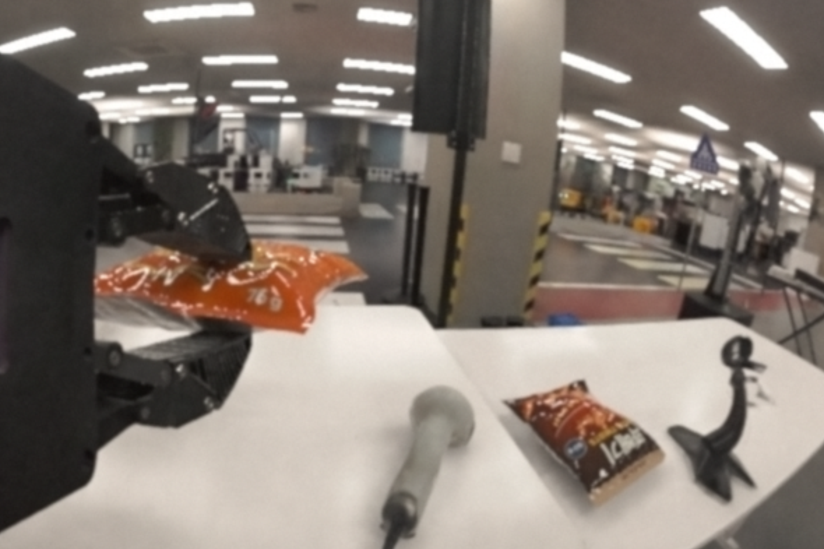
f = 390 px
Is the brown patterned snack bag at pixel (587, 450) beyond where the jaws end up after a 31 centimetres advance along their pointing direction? no
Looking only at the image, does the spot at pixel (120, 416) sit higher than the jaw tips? No.
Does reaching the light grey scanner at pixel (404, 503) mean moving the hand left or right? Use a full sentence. For alignment with the light grey scanner at pixel (404, 503), the direction of travel is right.
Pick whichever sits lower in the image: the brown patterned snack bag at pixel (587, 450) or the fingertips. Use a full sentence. The brown patterned snack bag at pixel (587, 450) is lower in the image.
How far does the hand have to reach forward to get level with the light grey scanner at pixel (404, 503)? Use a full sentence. The forward distance from the fingertips along the gripper's pointing direction to the light grey scanner at pixel (404, 503) is 8.1 centimetres.
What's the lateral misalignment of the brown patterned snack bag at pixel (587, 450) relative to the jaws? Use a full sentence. I need to move sideways to line up with the brown patterned snack bag at pixel (587, 450), and the move is 29.6 centimetres to the right.
